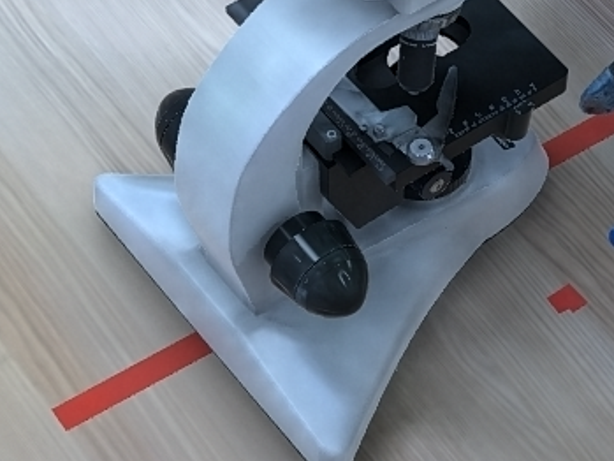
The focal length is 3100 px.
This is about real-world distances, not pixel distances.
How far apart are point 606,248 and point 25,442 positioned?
1.314 ft

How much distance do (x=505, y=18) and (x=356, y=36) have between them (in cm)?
15.6

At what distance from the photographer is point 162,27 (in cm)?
214.1

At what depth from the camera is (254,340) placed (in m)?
1.917

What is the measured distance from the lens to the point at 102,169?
2068 millimetres

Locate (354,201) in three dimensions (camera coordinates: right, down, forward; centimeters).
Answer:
(2.9, -1.8, 190.3)

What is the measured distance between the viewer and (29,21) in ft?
7.038

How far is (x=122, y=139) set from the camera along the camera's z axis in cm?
208.3

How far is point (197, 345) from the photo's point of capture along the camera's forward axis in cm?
198.3

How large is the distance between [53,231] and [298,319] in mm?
204

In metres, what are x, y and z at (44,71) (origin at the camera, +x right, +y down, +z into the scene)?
(-0.179, -0.109, 2.119)

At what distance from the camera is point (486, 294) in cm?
200.5

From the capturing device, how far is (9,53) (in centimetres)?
212.8

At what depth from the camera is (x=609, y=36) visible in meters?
2.133

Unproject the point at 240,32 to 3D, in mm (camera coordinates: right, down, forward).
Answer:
(-39, -115, 1807)
